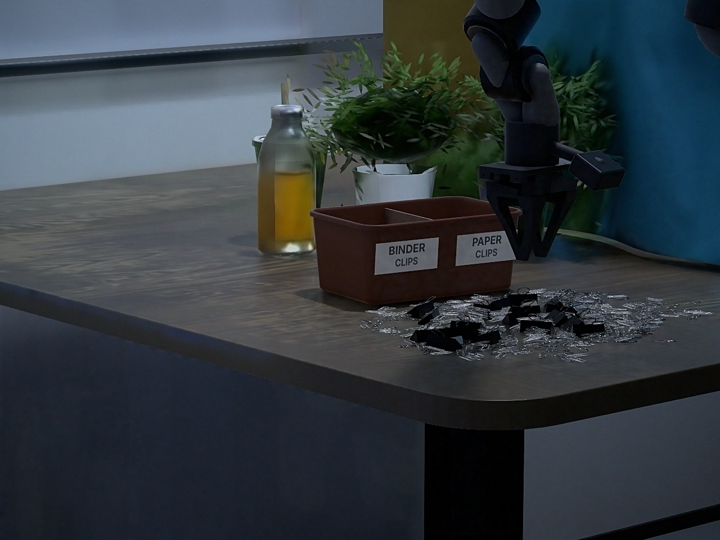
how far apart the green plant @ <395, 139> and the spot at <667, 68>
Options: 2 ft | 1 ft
1 ft
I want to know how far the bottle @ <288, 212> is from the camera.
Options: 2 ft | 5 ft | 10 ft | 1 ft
10 ft
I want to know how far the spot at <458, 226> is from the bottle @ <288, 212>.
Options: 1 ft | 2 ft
1 ft
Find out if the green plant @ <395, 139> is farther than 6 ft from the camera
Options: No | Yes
Yes
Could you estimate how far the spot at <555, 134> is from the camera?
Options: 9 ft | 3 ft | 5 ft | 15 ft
9 ft
